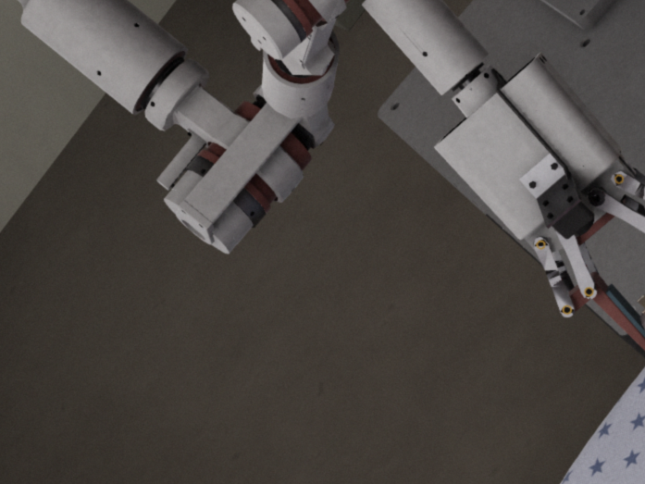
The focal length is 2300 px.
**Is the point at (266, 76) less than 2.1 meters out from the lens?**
Yes

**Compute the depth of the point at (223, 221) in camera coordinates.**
Roughly 1.74 meters

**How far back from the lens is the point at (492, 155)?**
Roughly 1.44 meters

